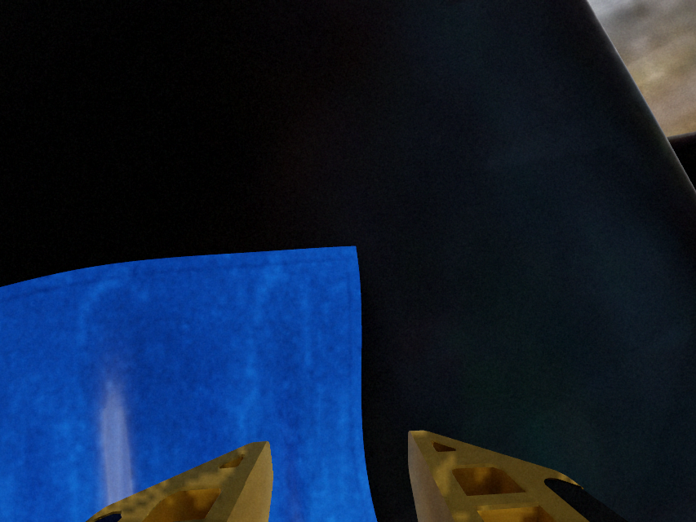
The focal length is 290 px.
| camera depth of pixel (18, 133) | 11.8 centimeters. |
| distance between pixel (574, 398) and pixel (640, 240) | 7.1 centimeters. |
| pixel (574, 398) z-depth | 11.5 centimeters. |
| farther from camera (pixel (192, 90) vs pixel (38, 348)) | Pixel (192, 90). |
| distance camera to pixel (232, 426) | 10.5 centimeters. |
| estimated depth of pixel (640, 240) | 12.3 centimeters. |
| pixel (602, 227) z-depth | 12.3 centimeters. |
